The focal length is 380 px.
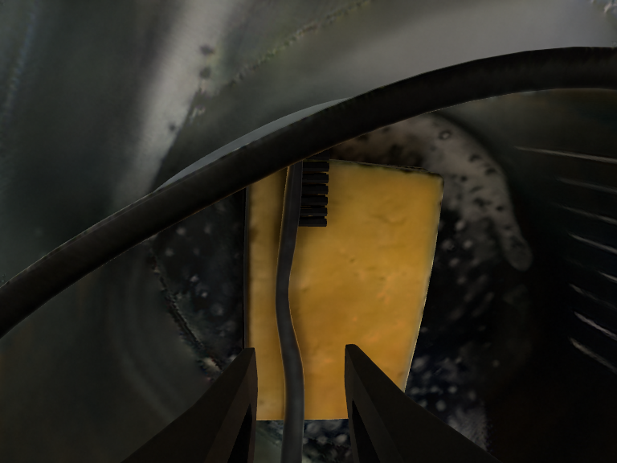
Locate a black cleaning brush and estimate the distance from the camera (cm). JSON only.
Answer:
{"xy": [289, 436], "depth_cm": 16.0}

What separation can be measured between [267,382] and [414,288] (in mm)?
73

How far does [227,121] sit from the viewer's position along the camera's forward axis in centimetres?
15.2

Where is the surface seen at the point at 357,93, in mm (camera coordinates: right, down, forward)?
(20, -57, 157)

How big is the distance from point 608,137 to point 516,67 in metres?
0.06

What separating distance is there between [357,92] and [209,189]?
0.12 metres

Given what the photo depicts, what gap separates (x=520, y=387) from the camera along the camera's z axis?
0.20m

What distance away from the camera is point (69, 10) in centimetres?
11.8

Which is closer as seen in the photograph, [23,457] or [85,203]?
[23,457]

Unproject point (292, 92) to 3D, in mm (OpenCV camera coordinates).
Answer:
(-7, -55, 152)

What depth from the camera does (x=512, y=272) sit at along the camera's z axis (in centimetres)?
19.2

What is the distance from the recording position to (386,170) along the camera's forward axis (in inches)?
5.66

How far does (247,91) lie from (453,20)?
87 mm

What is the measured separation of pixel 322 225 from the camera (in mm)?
138

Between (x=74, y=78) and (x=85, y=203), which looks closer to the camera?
(x=74, y=78)

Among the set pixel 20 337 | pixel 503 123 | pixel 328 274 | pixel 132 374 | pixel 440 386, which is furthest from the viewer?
pixel 440 386

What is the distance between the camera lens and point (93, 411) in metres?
0.14

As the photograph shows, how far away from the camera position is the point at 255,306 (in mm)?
150
